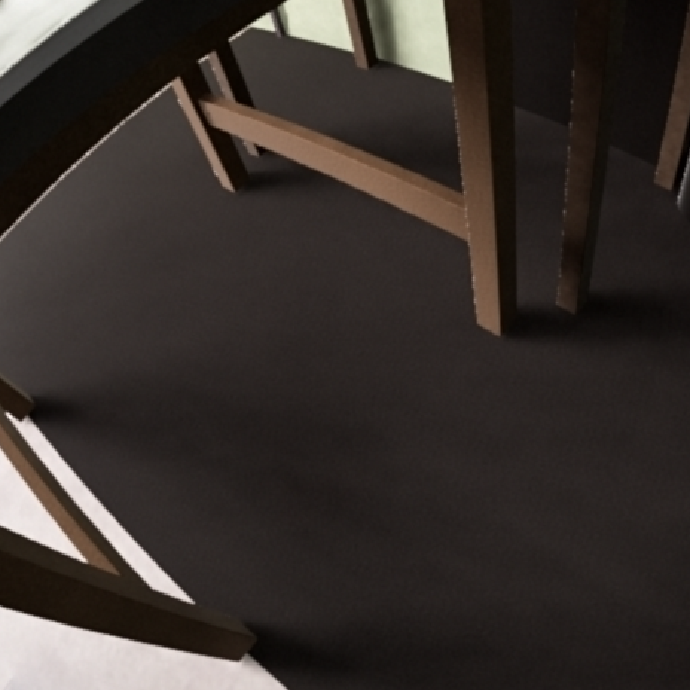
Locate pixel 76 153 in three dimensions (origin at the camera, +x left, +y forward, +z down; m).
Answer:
(0.165, 0.355, -0.118)

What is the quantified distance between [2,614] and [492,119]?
114.0cm

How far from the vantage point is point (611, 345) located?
983 millimetres

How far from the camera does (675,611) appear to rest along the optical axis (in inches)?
29.15

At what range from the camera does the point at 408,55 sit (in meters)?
1.481

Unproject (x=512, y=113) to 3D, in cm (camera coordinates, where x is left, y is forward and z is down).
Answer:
(-18.3, 69.2, -27.4)

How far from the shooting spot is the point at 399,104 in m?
1.436

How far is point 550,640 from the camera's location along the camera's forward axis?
769 mm

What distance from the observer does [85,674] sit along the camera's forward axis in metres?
0.906

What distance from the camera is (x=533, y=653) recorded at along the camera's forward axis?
0.766 m

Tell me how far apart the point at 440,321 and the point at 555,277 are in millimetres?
221

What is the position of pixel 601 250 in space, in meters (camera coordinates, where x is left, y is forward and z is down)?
(-0.460, 1.088, -0.183)

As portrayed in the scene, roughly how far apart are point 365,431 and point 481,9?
66.0cm

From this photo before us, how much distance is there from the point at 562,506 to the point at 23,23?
0.864 m

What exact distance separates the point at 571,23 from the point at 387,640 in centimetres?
112.9

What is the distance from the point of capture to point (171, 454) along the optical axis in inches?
42.45

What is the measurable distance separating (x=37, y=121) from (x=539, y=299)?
94.5 centimetres

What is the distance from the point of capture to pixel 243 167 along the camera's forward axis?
1.369m
